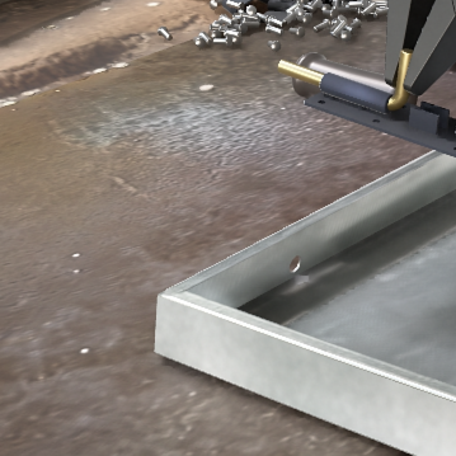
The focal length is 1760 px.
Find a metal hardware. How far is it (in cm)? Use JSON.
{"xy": [412, 123], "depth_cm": 68.0}
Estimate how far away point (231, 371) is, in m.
0.66
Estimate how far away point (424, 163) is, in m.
0.77
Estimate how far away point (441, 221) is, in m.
0.78
